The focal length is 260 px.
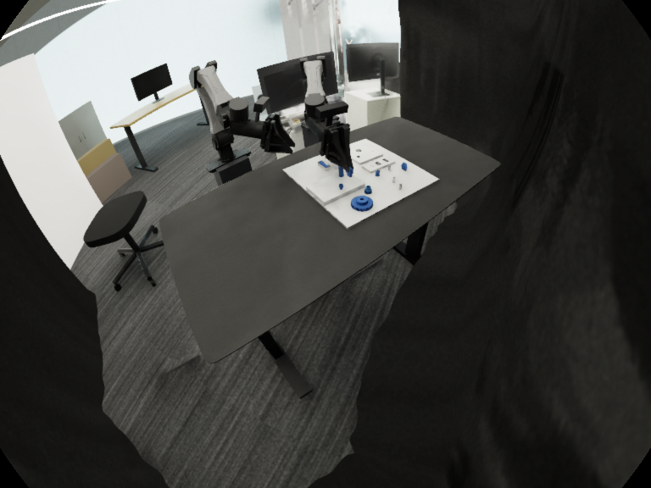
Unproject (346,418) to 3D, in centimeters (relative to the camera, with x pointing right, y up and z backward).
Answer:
(8.9, -75.4, -96.7)

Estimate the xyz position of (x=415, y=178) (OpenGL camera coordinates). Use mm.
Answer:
(295, 214, -812)

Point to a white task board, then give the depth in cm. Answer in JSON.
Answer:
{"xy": [314, 176], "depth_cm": 85.8}

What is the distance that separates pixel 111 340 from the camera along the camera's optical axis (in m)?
1.252

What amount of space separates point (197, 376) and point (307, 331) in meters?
0.625

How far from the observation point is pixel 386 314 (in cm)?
130.2

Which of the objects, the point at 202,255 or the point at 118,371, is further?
the point at 118,371

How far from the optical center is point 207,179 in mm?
2406

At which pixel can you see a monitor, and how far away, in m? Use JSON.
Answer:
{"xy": [359, 58], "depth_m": 1.847}

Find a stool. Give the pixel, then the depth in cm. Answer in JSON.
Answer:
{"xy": [129, 211], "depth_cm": 135.4}

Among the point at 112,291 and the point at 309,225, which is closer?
the point at 309,225

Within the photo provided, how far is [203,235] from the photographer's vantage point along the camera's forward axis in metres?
0.721

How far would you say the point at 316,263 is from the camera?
0.617m

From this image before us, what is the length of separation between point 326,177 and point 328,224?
0.199 metres

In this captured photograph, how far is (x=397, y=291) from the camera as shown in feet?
4.569

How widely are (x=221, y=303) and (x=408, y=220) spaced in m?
0.518

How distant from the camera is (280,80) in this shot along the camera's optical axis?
1491 millimetres

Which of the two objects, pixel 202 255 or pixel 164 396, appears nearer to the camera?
pixel 202 255

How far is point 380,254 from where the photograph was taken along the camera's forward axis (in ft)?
2.027

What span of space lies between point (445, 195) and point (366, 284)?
2.615 ft
